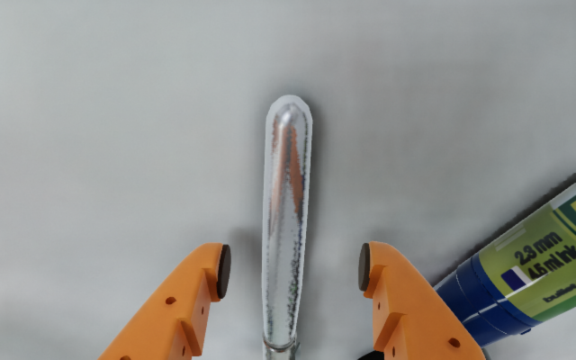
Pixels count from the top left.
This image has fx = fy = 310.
Q1. Gripper pointing at the point at <446, 244> with under 0.91 inches of offset from its axis? (yes/no)
A1. No

Q2. I need the distance from the fingertips to the point at <353, 12>. Report lengths in inches. A rough figure will do.
A2. 2 inches

Q3. I need to center on the point at <31, 289>. Shift left or right?
A3. Left

